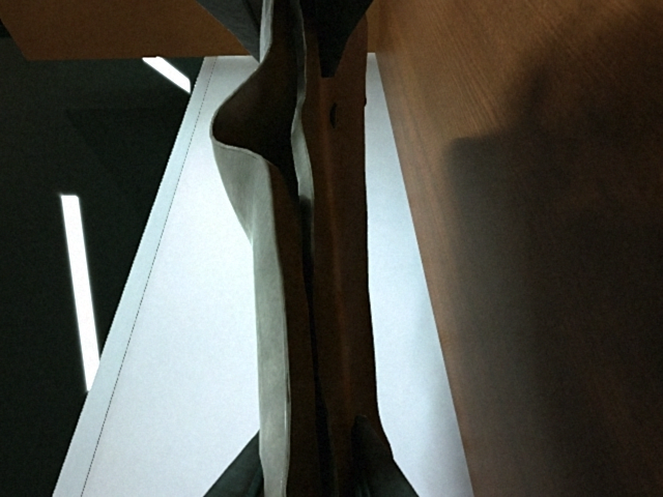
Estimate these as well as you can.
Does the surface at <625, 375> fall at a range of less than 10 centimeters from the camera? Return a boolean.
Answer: false
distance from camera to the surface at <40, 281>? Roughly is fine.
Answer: The camera sees the surface at <40, 281> at a depth of 53 centimeters.
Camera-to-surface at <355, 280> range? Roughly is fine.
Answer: The camera depth at the surface at <355, 280> is 28 centimeters.
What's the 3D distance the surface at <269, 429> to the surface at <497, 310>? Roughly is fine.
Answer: The direct distance between the surface at <269, 429> and the surface at <497, 310> works out to 25 centimeters.
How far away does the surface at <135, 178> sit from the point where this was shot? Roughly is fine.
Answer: The distance between the lens and the surface at <135, 178> is 66 centimeters.
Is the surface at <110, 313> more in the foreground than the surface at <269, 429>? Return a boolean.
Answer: false
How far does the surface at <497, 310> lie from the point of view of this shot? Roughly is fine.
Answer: Measured from the camera, the surface at <497, 310> is 27 centimeters away.
